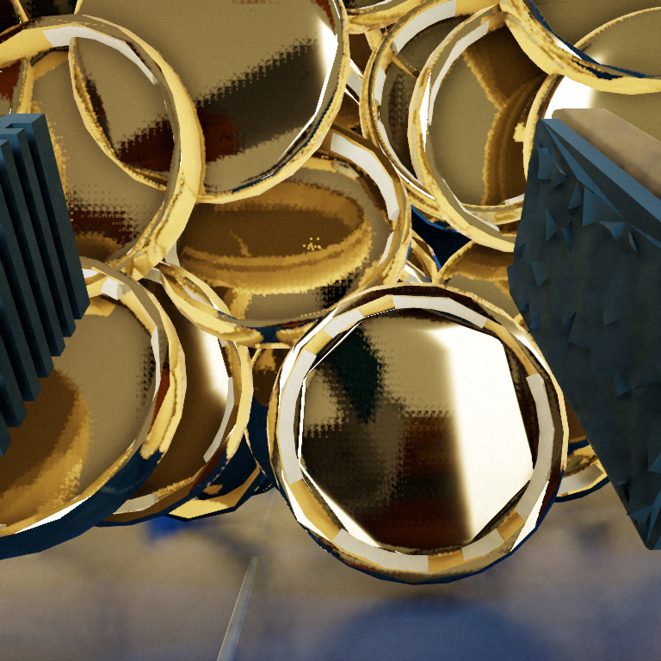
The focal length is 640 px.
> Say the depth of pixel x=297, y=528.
Maybe 20.8 centimeters.
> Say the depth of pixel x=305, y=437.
Maybe 15.3 centimeters.
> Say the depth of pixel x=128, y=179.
Maybe 15.2 centimeters.
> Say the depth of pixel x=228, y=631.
Maybe 12.5 centimeters.
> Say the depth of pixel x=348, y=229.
Maybe 16.6 centimeters.
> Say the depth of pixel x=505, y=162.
Maybe 17.7 centimeters.
